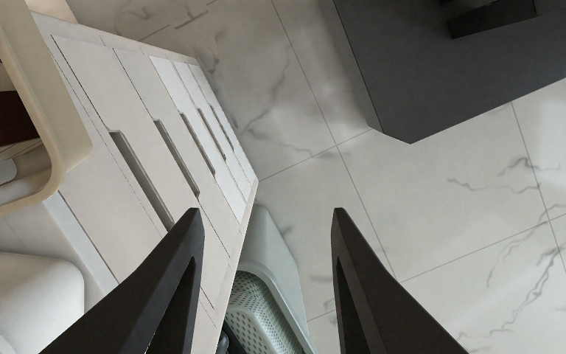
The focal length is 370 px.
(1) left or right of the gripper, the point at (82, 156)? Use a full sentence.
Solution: To grasp the point at (82, 156), the jaws have to slide left.
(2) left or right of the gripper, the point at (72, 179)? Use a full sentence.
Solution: To grasp the point at (72, 179), the jaws have to slide left.
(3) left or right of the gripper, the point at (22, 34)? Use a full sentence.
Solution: To grasp the point at (22, 34), the jaws have to slide left.
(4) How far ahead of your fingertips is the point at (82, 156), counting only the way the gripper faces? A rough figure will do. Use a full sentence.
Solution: Looking down the gripper's axis, the fingertips are behind the point at (82, 156) by 5 inches.
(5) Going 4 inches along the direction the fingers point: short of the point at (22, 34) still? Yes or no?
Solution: yes
